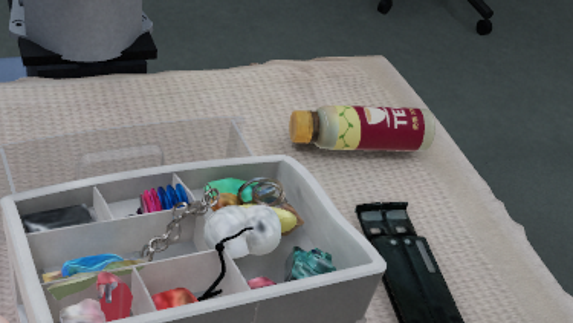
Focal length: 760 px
Prompt: how long the bottle @ (362, 127) is? A rough figure will do.
Response: 15cm

Prompt: Could you tell me the width of the bottle @ (362, 127)? A rough figure will do.
Response: 5cm

